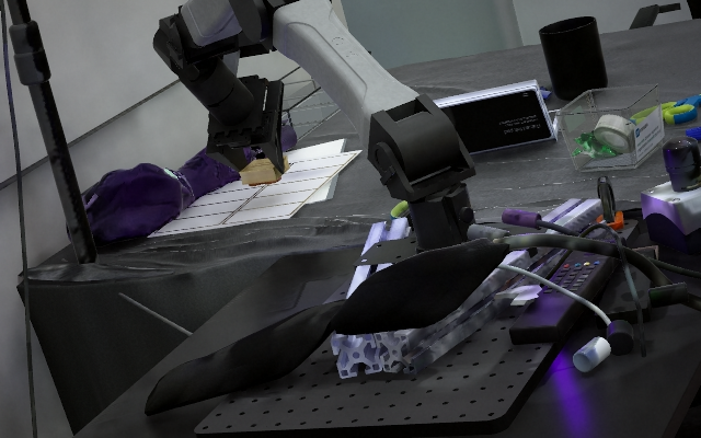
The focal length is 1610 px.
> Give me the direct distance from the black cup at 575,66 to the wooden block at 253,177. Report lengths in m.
0.48 m
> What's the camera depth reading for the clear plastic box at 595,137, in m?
1.92 m
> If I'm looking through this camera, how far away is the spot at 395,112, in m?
1.63 m
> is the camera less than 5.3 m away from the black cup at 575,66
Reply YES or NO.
YES
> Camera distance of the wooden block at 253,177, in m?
2.16 m
